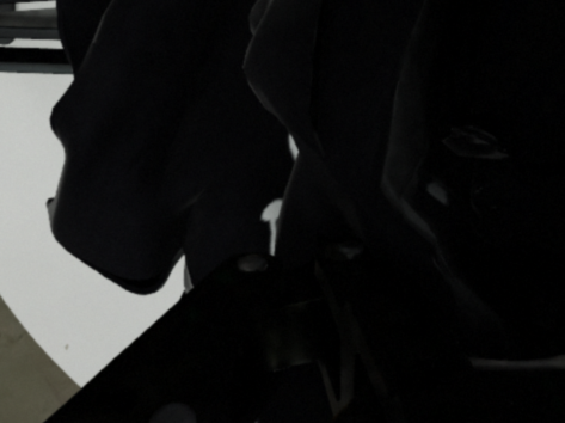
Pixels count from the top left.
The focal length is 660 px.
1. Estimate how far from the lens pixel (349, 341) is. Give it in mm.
100 millimeters
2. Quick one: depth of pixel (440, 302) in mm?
109 millimeters
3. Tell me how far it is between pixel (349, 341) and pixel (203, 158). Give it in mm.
91 millimeters
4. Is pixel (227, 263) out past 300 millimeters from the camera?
Nope
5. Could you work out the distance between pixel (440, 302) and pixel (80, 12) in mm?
128 millimeters
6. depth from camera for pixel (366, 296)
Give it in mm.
100 millimeters
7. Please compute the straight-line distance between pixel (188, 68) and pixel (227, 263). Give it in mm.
83 millimeters
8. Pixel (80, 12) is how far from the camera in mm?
179 millimeters
